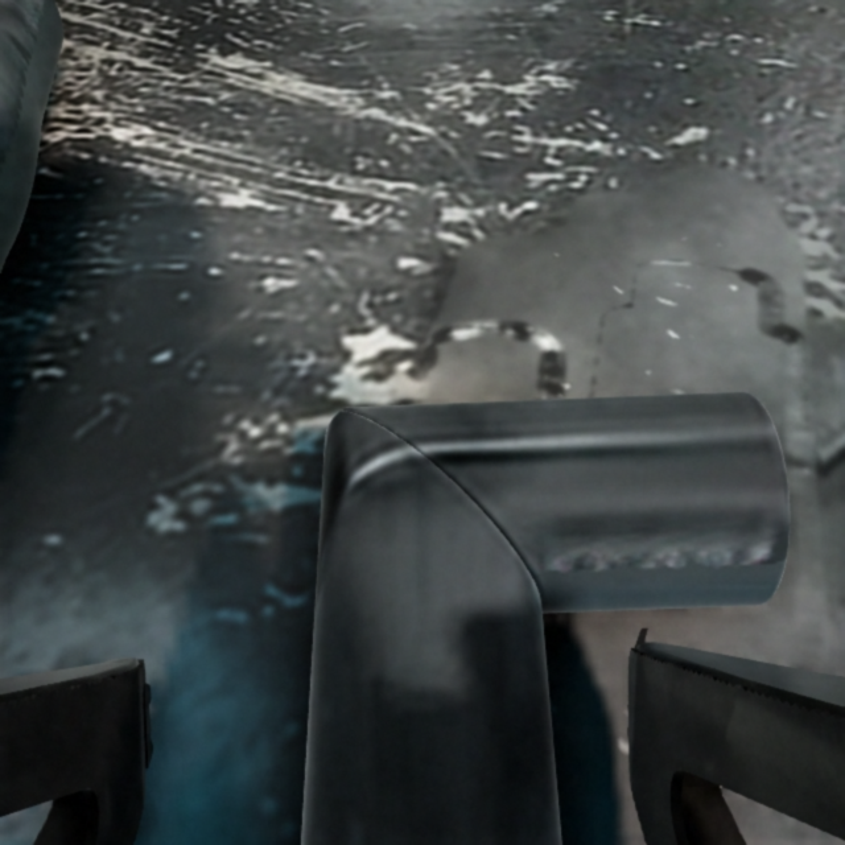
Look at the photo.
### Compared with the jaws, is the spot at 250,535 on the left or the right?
Left.

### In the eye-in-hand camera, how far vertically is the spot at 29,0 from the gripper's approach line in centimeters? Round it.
Up 10cm.

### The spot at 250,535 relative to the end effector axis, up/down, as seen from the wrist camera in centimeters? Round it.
Up 1cm.

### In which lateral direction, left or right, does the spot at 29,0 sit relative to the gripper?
Left.

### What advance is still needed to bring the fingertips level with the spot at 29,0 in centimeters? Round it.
~8cm.

